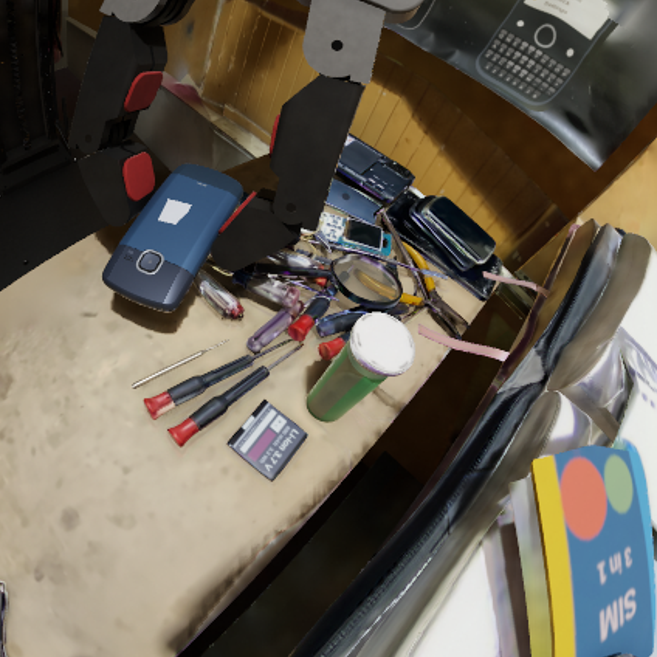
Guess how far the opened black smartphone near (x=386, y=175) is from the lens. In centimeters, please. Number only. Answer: 41.7
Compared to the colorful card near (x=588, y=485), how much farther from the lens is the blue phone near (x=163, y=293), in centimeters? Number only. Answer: 14.1
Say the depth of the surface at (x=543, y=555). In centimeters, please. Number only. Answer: 6.7
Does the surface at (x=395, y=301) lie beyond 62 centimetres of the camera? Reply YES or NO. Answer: NO
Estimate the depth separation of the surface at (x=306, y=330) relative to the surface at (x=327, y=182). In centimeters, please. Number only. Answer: 8.9
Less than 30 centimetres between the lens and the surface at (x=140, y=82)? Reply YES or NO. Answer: YES
